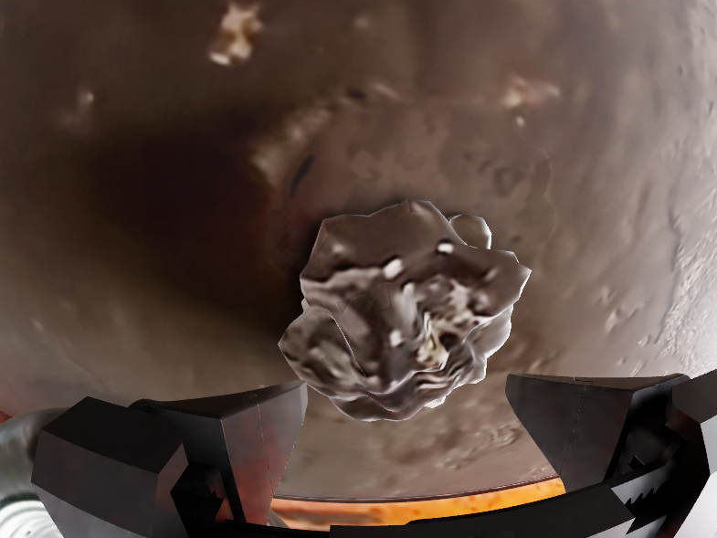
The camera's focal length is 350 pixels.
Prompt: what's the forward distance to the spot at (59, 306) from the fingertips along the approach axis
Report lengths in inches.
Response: 1.1 in.

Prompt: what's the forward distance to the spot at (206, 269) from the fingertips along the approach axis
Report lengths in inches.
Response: 0.7 in.

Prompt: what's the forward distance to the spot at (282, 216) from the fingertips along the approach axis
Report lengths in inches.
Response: 0.3 in.

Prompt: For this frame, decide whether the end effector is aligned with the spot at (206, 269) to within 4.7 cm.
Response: No.

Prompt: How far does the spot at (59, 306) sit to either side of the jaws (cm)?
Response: Left 21.6 cm.

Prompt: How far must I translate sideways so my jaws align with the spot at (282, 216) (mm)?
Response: Left 52 mm.

